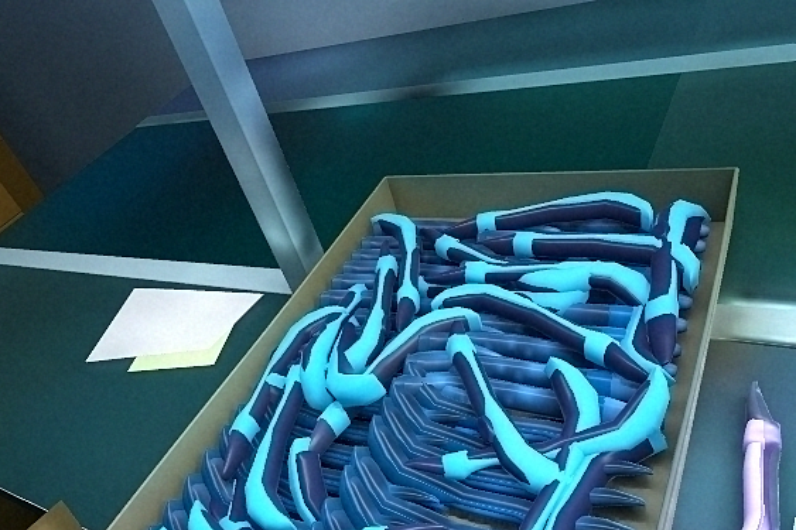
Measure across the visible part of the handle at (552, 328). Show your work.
Physical size ~ 16.6 cm
Endpoints: (445, 290), (630, 356)
Size in the image = sqrt((630 - 445)**2 + (356 - 290)**2) = 196 px
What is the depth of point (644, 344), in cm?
46.7
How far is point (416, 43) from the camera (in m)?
1.220
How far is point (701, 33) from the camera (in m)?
0.866
